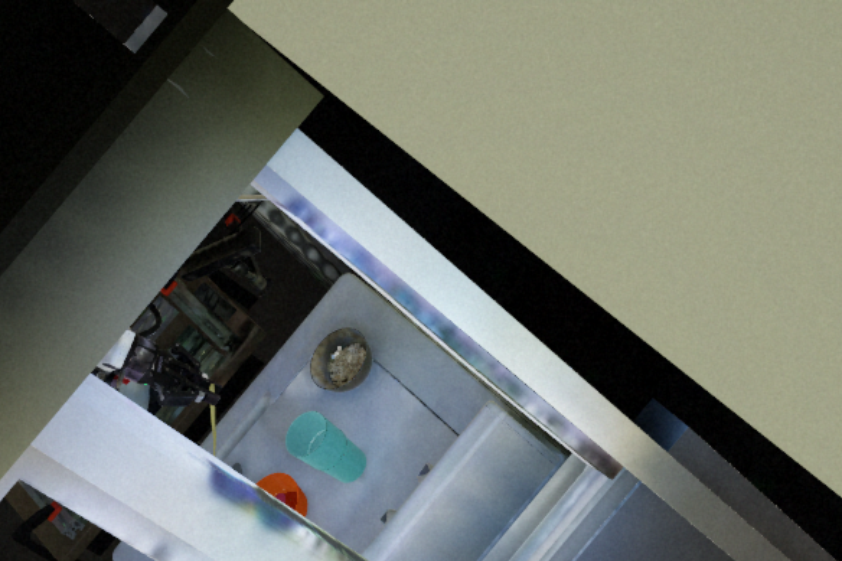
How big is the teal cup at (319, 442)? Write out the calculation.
True size: about 15.4 cm
Edge pixels: (291, 424), (363, 472)
Apparent size = sqrt((363 - 291)^2 + (472 - 424)^2) = 87 px
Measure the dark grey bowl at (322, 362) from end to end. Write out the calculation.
True size: about 11.9 cm
Edge pixels: (318, 386), (365, 338)
Apparent size = sqrt((365 - 318)^2 + (386 - 338)^2) = 67 px
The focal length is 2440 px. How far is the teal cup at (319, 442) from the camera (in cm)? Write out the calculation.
Distance = focal length * true size / apparent size = 2440 * 15.4 / 87 = 431.9 cm
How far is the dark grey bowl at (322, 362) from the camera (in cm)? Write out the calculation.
Distance = focal length * true size / apparent size = 2440 * 11.9 / 67 = 433.4 cm
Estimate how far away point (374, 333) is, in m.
4.392
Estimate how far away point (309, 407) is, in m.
4.400
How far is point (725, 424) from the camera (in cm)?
505.1
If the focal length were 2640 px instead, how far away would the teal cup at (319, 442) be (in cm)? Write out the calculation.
Distance = focal length * true size / apparent size = 2640 * 15.4 / 87 = 467.3 cm
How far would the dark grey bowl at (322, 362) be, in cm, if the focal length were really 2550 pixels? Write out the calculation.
Distance = focal length * true size / apparent size = 2550 * 11.9 / 67 = 452.9 cm
